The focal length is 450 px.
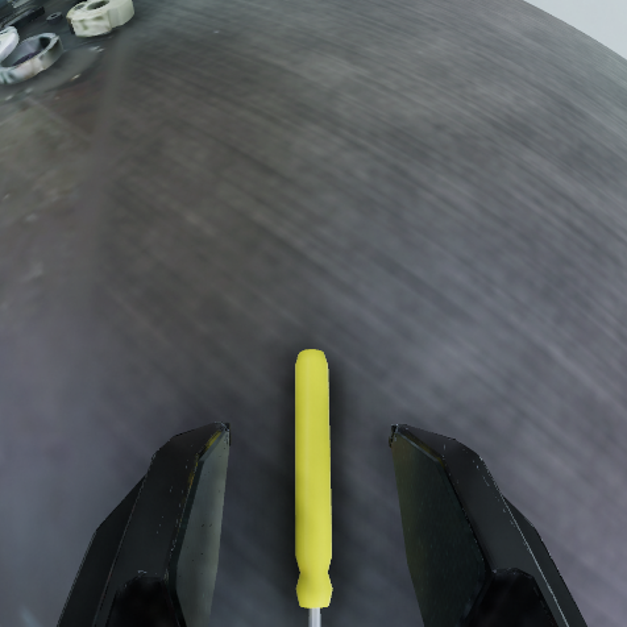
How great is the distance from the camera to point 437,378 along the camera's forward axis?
11.8 centimetres

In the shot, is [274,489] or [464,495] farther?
[274,489]

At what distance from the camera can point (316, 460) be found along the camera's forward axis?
0.323 ft

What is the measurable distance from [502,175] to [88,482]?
6.80 inches

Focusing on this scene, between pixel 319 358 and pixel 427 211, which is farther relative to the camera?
pixel 427 211

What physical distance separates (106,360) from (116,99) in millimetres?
127

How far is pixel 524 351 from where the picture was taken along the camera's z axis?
0.406ft

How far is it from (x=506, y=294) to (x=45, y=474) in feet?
0.475

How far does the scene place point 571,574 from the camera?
0.093 meters

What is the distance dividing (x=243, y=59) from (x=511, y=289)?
157mm

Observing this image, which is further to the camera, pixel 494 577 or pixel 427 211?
pixel 427 211

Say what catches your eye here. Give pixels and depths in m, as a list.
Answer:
- cream notched disc [112, 5]: 0.202 m
- yellow screwdriver [315, 491]: 0.095 m
- grey ring [11, 69]: 0.179 m

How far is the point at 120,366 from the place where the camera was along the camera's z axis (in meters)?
0.116

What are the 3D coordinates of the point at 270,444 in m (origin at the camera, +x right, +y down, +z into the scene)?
(-0.011, 0.032, 0.108)

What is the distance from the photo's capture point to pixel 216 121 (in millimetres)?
165

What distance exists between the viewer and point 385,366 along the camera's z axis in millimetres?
119

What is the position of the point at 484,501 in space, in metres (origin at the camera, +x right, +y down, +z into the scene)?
(0.025, 0.027, 0.059)

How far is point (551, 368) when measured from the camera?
121 mm
